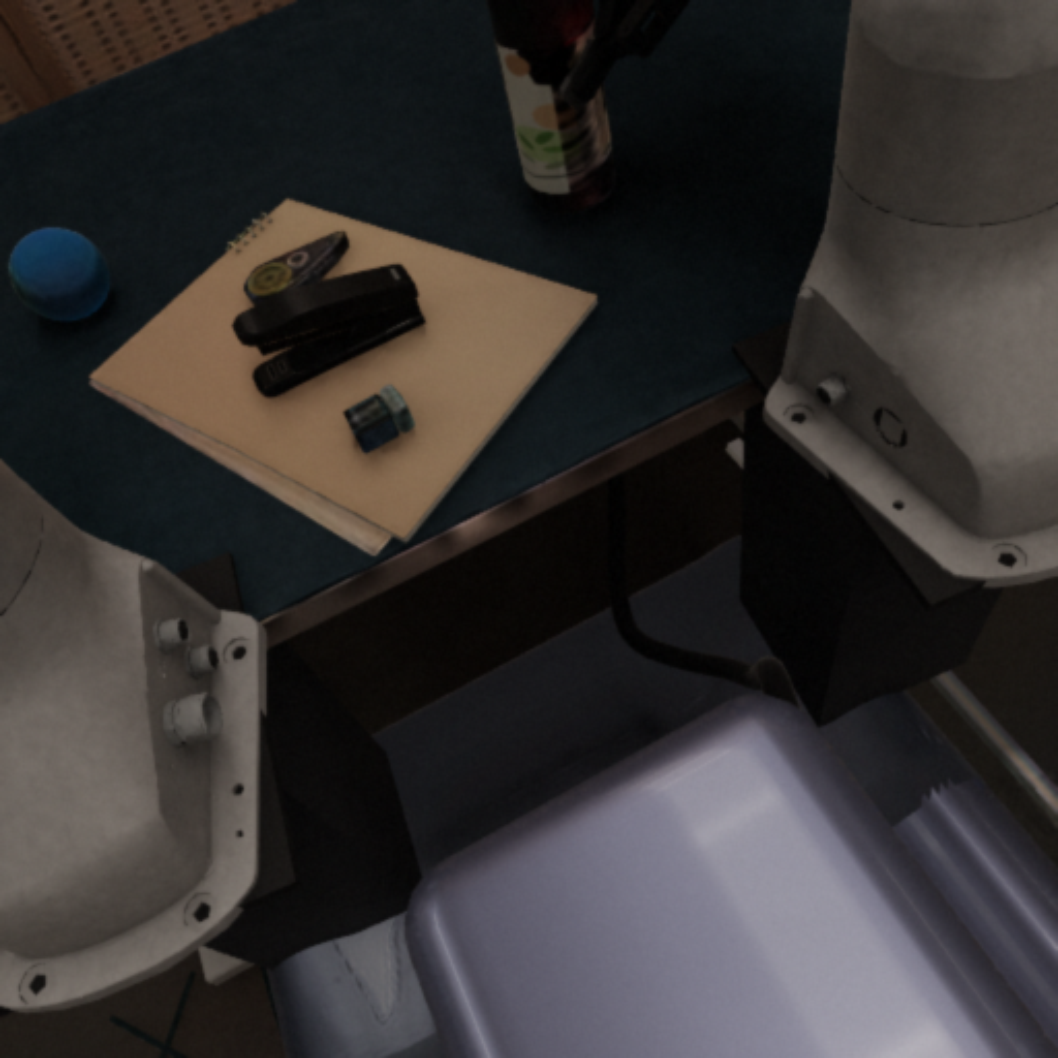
For my lab report, what is the width of the small dark blue container located at <360, 416>, in cm? Reply in plain English.
Answer:
In reality, the small dark blue container located at <360, 416> is 2.5cm wide.
Along the viewing direction, how far away is the blue ball located at <52, 263>, in cm? Reply in plain English.
Answer:
The blue ball located at <52, 263> appears at a camera distance of 64.2cm.
What's the 3D distance the dark bottle located at <571, 176> to the blue ball located at <52, 263>, in cm? Reply in plain English.
Answer:
The vector from the dark bottle located at <571, 176> to the blue ball located at <52, 263> has a length of 37.6cm.
